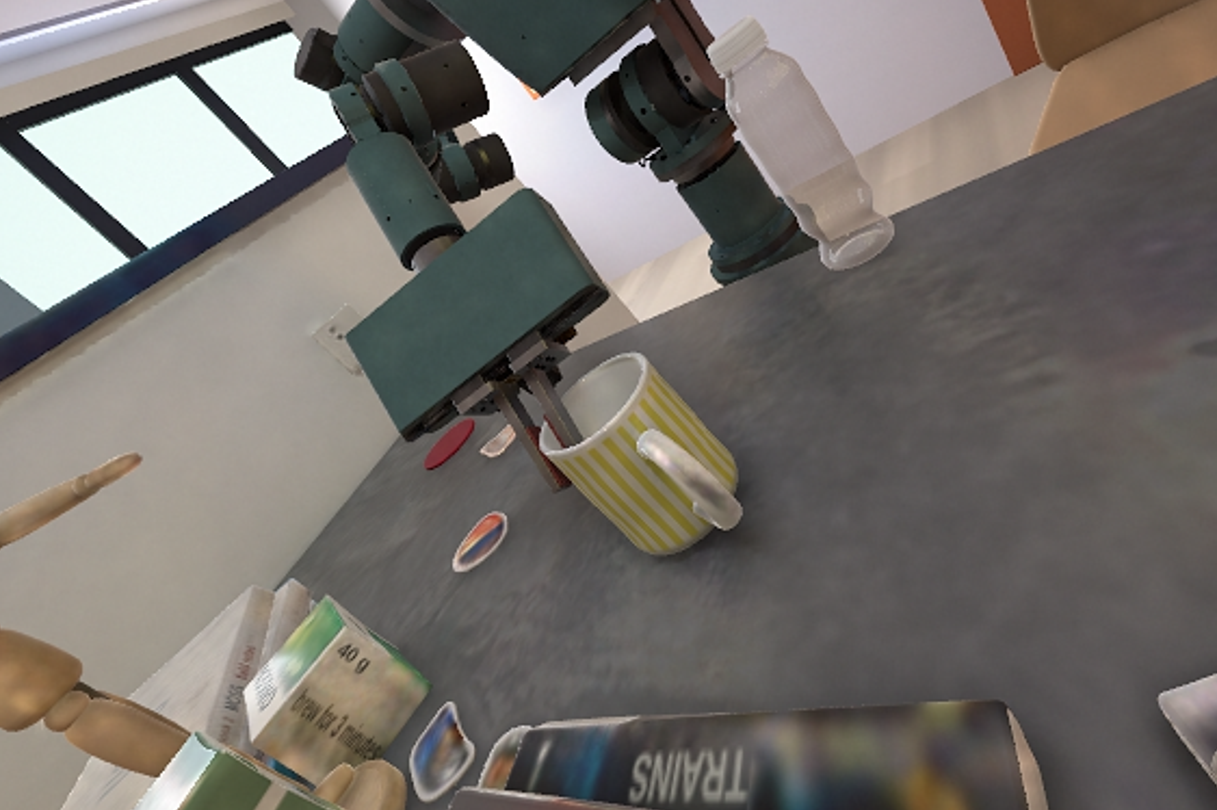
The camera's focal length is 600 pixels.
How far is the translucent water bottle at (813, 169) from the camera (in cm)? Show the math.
Actual span ~ 17.4 cm
Opposite edges: (742, 57), (870, 257)
Span in pixels = sqrt((870 - 742)**2 + (257 - 57)**2) = 237 px
Distance = focal length * actual span / span in pixels = 600 * 17.4 / 237 = 44.1 cm
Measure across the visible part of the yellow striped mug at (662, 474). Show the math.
Actual span ~ 12.0 cm
Opposite edges: (573, 385), (714, 526)
Span in pixels = sqrt((714 - 573)**2 + (526 - 385)**2) = 199 px
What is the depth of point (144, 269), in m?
0.79
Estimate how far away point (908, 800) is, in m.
0.17
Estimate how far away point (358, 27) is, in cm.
78.3
